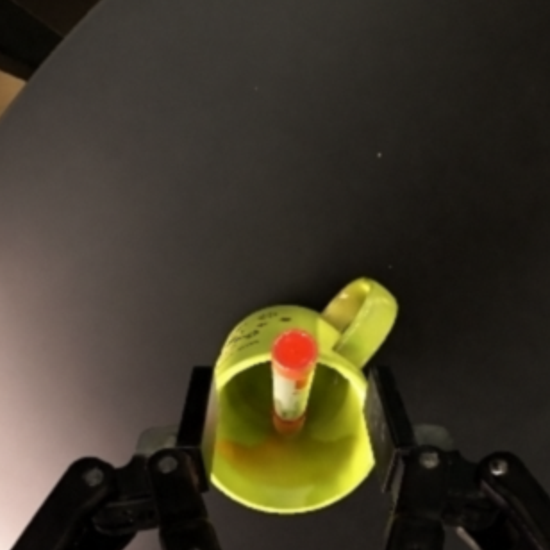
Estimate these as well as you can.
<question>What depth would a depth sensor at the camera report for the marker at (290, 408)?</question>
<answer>20 cm.</answer>
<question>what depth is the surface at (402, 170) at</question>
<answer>27 cm.</answer>
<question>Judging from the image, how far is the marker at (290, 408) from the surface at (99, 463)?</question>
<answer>11 cm.</answer>
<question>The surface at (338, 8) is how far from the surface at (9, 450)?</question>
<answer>41 cm.</answer>
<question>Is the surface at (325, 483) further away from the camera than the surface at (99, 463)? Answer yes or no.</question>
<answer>Yes.</answer>
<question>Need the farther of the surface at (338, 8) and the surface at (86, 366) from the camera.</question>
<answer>The surface at (86, 366).</answer>
